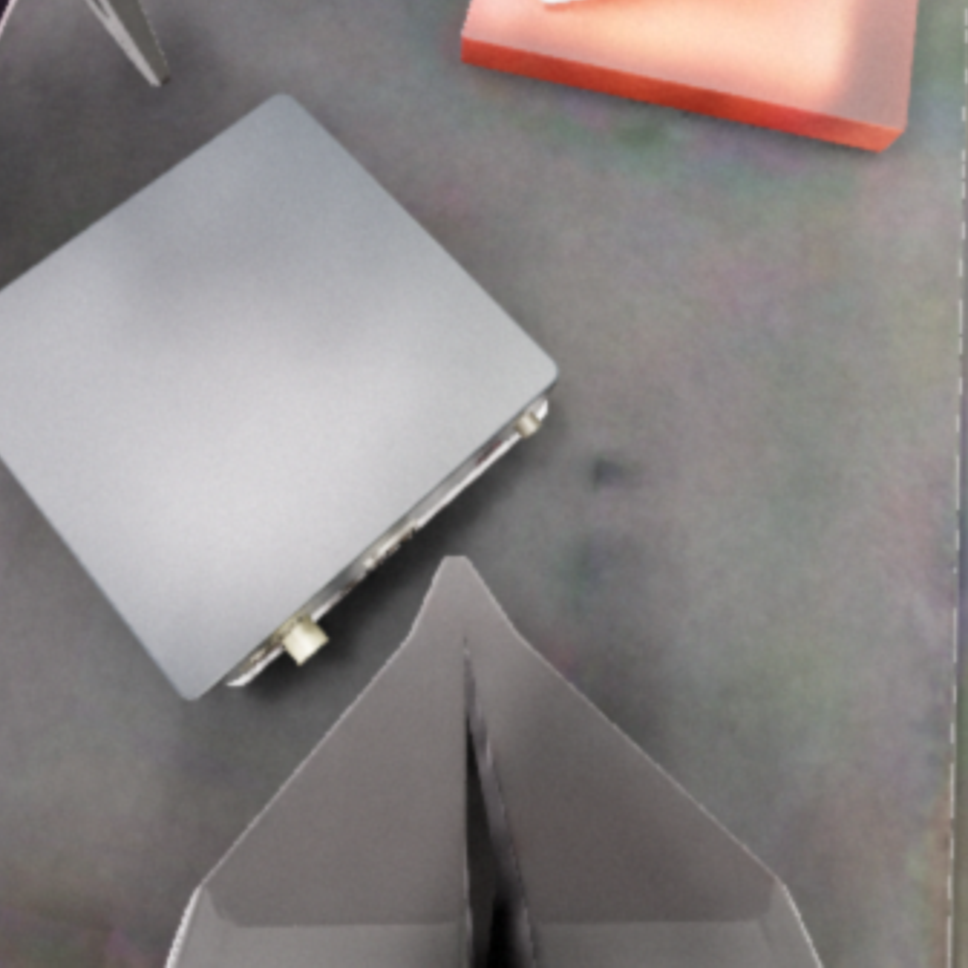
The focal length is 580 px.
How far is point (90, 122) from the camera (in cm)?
17.9
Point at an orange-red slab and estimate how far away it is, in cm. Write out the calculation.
Location: (813, 67)
Opposite edges: (473, 2), (912, 42)
Apparent size = sqrt((912 - 473)^2 + (42 - 2)^2) = 441 px
Real size: about 13.3 cm
Depth = focal length * real size / apparent size = 580 * 13.3 / 441 = 17.5 cm
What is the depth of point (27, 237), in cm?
17.0
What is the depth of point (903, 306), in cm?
16.7
